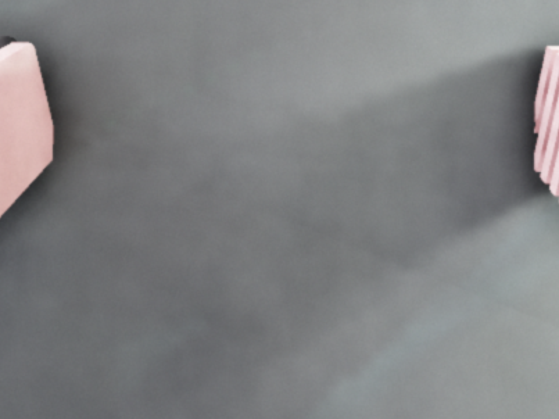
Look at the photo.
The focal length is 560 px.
What depth does the camera see pixel (512, 408) at? [millimeters] Number only.
93
Report the depth value at pixel (450, 92). [millimeters] Number only.
92
distance camera pixel (411, 58)
[millimeters] Number only.
92
